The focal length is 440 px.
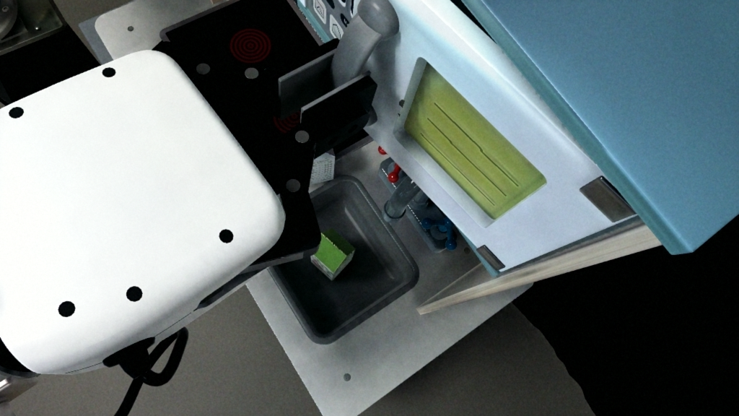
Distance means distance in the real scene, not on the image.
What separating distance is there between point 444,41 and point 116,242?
138mm

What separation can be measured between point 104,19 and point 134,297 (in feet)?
1.905

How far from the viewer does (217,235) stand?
0.519ft

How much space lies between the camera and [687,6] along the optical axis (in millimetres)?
163

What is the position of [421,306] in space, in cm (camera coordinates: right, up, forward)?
(5.6, -10.7, 48.4)

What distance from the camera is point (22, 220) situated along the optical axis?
0.482ft

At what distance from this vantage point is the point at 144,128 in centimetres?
16.6

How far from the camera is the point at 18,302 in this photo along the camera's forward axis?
0.140m

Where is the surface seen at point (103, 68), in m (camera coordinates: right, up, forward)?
(-0.105, 0.055, 0.174)

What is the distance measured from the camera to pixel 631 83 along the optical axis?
0.491 ft

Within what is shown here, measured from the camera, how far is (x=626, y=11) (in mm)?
159

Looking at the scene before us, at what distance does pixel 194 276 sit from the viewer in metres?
0.154

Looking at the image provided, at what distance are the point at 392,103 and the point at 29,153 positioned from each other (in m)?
0.157

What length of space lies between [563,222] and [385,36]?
4.25 inches

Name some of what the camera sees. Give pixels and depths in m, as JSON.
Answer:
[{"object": "faucet spout", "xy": [390, 207], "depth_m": 0.406}, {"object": "green box", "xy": [334, 261], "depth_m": 0.487}, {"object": "blue faucet handle", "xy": [446, 223], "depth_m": 0.478}]

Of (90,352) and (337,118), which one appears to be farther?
(337,118)

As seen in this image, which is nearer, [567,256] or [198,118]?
[198,118]

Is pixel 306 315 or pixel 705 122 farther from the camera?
pixel 306 315
